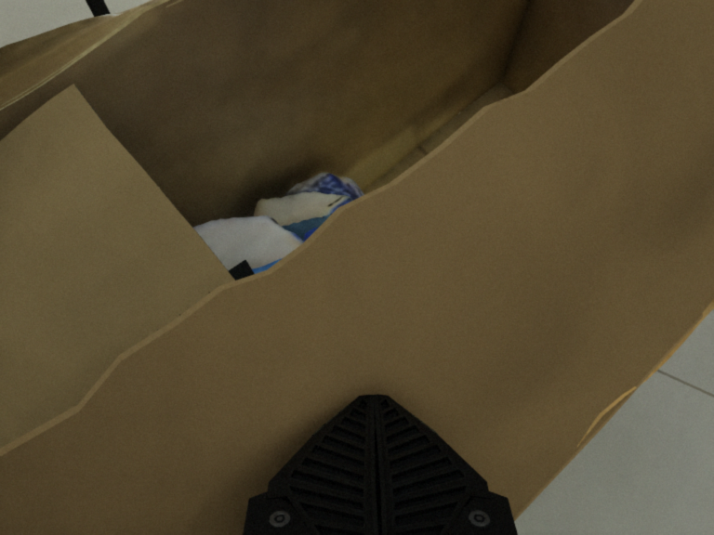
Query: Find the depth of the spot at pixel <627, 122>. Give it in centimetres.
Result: 19.7
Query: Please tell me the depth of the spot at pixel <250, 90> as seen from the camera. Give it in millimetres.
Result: 449
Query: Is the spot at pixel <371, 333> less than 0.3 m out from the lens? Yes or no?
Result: yes
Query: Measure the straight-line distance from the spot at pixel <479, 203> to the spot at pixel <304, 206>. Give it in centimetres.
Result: 35.4
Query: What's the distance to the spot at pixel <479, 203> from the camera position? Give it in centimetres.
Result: 16.8
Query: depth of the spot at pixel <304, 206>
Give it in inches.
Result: 20.0
